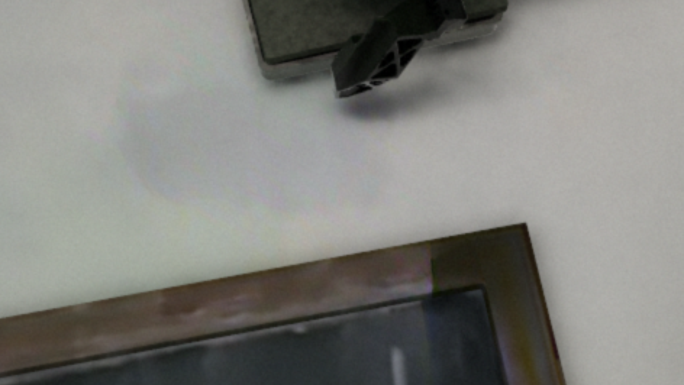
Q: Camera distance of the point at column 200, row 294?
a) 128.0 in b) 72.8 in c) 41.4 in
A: c
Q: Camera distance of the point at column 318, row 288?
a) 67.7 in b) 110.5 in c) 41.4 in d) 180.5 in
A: c
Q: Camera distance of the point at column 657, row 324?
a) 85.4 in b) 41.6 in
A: b
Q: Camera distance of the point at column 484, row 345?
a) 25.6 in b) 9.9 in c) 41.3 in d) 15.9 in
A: c
